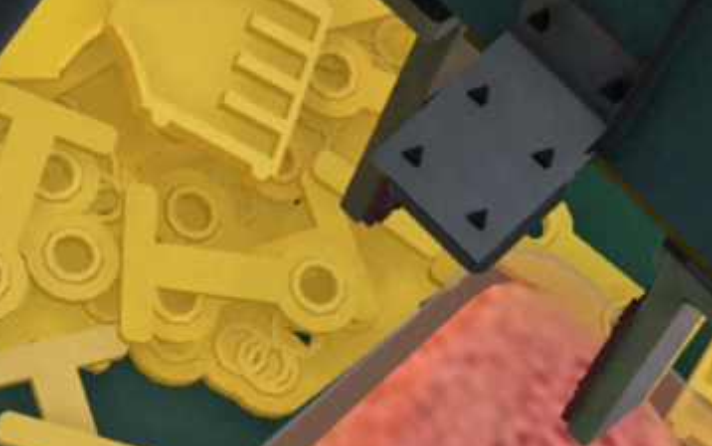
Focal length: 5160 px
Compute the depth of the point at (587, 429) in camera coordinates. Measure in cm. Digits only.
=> 97.4
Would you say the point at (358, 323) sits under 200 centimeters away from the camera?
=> yes
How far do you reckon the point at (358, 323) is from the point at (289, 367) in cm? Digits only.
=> 2.0
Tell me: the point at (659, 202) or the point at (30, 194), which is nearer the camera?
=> point at (659, 202)
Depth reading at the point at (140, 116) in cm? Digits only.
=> 108.6
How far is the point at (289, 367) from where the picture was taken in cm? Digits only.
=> 109.0
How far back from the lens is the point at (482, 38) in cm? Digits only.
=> 91.7
